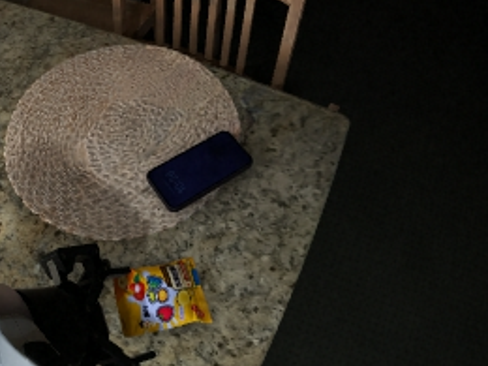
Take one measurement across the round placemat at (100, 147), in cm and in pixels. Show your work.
Actual size ≈ 37.1 cm
Endpoints: (7, 171), (238, 113)
Size in the image = sqrt((238 - 7)^2 + (171 - 113)^2) = 238 px
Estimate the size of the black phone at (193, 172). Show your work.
Actual size ≈ 14.4 cm
Endpoints: (157, 195), (241, 144)
Size in the image = sqrt((241 - 157)^2 + (195 - 144)^2) = 98 px
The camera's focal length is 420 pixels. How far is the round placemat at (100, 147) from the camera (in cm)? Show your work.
Depth = focal length * actual size / size in the image = 420 * 37.1 / 238 = 65.5 cm
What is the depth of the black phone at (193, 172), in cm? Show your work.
Depth = focal length * actual size / size in the image = 420 * 14.4 / 98 = 61.7 cm
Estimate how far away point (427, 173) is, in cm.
172.7
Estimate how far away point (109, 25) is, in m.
1.263
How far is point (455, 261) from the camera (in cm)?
147.0
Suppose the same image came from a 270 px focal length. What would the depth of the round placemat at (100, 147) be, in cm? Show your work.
Depth = focal length * actual size / size in the image = 270 * 37.1 / 238 = 42.1 cm
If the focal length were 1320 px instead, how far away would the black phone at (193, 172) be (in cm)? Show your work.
Depth = focal length * actual size / size in the image = 1320 * 14.4 / 98 = 194.0 cm
